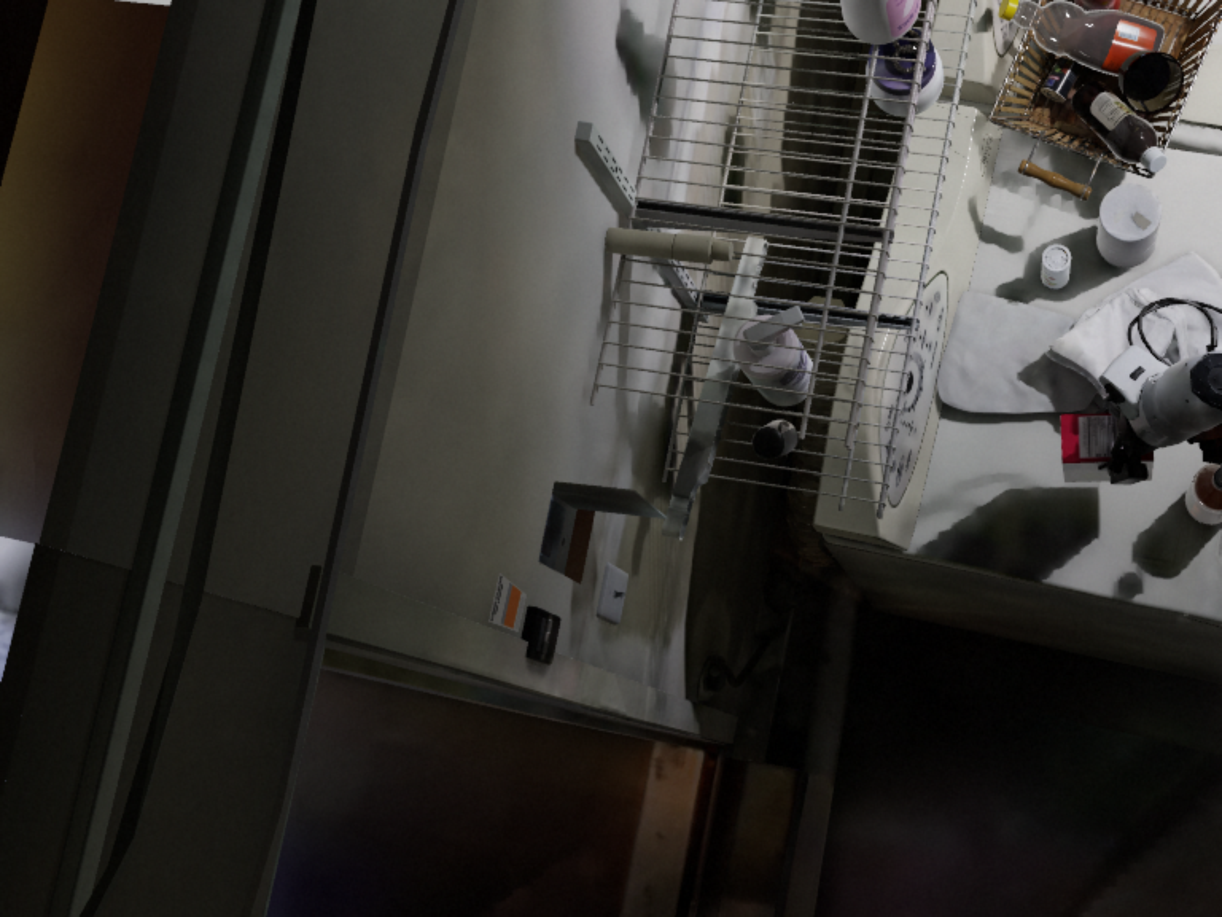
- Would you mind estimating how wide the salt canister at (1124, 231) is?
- 0.08 m
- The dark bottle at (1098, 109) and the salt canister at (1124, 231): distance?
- 0.21 m
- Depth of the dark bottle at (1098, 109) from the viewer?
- 2.64 m
